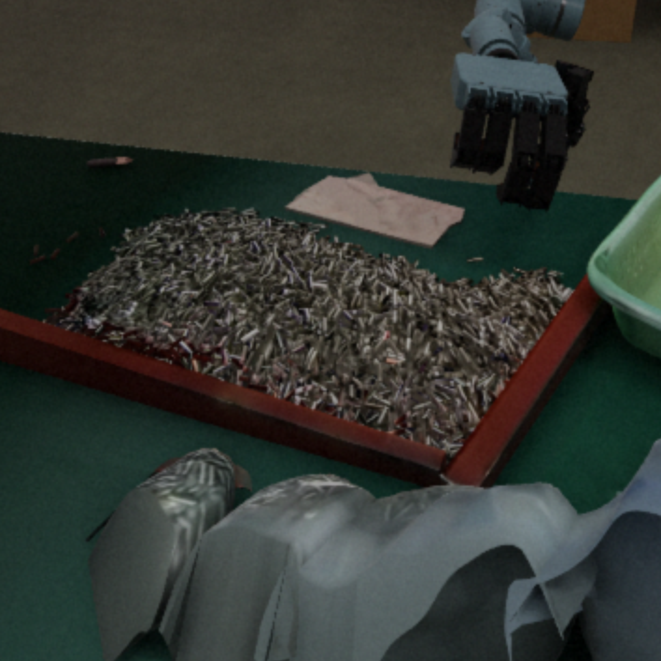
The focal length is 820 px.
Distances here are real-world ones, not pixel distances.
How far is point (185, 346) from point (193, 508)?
0.181 m

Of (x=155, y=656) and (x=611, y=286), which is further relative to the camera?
(x=611, y=286)

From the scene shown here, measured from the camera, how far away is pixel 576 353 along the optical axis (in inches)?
29.24

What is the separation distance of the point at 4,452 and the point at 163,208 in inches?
15.31

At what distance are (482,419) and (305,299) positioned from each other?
0.209 metres

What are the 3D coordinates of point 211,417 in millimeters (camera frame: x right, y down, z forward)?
(-103, 75, 727)

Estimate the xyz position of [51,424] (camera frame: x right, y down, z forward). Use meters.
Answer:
(-0.248, 0.084, 0.755)

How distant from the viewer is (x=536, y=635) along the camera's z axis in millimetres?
500

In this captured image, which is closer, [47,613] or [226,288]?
[47,613]

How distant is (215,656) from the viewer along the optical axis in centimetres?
53.6

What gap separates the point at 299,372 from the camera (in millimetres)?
726

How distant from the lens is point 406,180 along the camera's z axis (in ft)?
3.335

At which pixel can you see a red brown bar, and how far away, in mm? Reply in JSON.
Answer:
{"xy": [568, 344], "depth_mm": 723}

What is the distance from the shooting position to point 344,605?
47.4 centimetres

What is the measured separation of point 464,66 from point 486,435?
380 mm

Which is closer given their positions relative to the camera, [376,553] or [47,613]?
[376,553]

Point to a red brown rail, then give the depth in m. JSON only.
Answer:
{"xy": [245, 404], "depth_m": 0.699}

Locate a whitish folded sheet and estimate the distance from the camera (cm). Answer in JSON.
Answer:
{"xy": [396, 223], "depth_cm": 93.8}

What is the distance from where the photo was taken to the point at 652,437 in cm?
67.2

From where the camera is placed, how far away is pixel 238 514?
581mm
